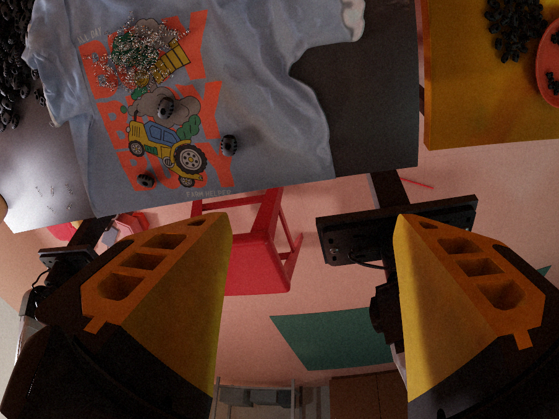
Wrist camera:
the spot at 448,38 z-depth (centimeters): 35
the spot at 152,47 z-depth (centimeters): 19
the spot at 477,50 z-depth (centimeters): 36
the spot at 152,47 left or right of hand: left
